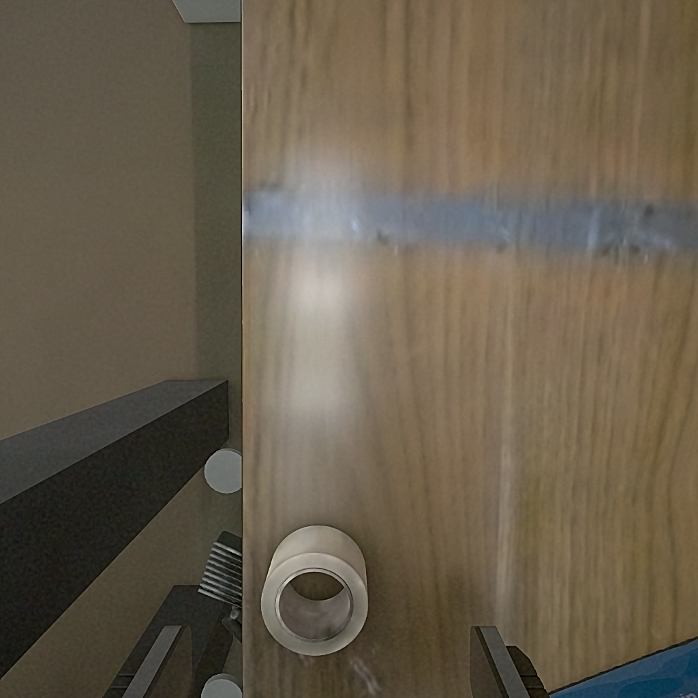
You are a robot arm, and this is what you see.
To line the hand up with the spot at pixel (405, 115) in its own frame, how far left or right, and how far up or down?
28mm to the right, 181mm up.
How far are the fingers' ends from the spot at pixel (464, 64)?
211mm.
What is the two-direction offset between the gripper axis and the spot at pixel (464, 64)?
50mm to the right, 200mm up.
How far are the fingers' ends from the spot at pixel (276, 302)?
120mm.
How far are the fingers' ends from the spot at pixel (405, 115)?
189mm.
